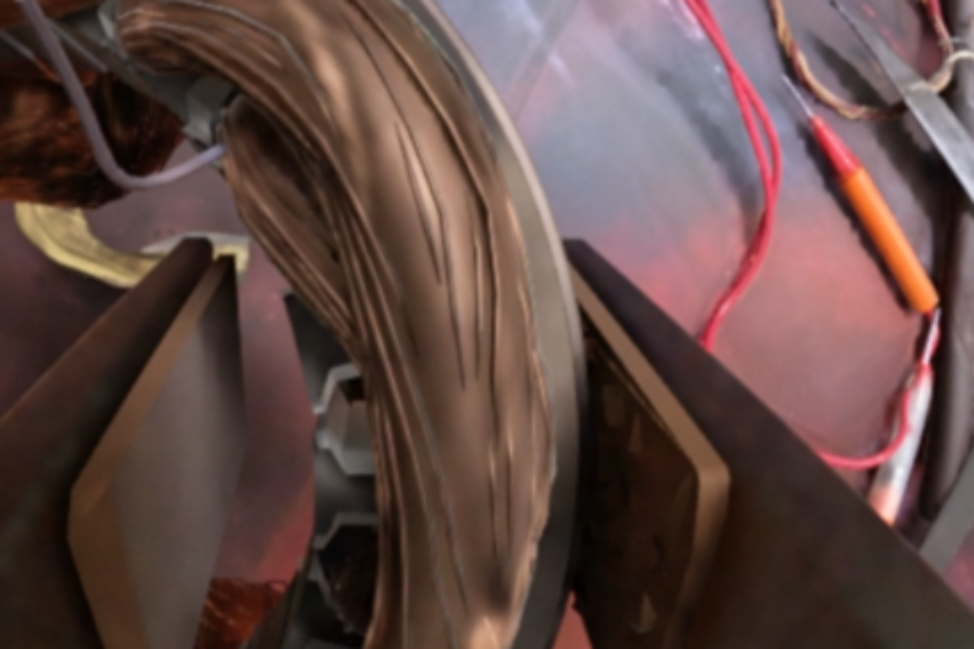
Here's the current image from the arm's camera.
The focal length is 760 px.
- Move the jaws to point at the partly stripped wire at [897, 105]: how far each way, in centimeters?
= right by 17.2, up by 2.2
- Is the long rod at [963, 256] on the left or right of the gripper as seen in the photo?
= right
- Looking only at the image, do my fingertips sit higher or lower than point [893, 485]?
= higher
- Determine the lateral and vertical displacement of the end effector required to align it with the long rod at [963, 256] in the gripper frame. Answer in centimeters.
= right by 19.1, down by 2.3
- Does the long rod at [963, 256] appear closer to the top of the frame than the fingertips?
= yes
